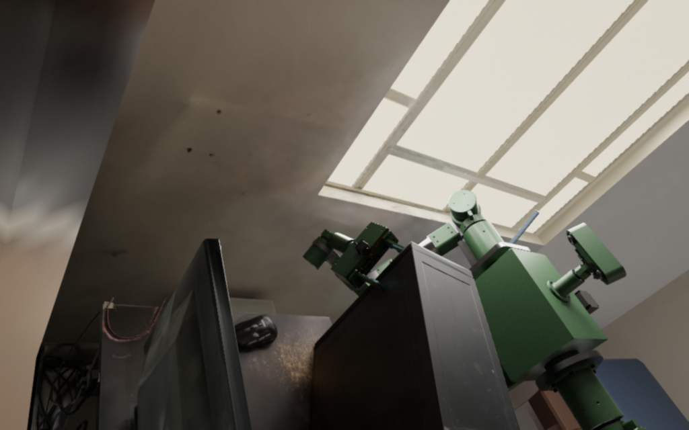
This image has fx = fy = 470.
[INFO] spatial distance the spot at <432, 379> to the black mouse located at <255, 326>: 506 mm
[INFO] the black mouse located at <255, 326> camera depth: 1100 mm
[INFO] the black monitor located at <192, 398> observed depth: 613 mm
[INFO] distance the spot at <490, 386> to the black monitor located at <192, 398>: 488 mm
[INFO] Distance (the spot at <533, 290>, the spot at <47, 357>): 1505 mm
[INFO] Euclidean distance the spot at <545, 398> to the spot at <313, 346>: 1282 mm
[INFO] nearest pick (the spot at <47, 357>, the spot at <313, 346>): the spot at <313, 346>
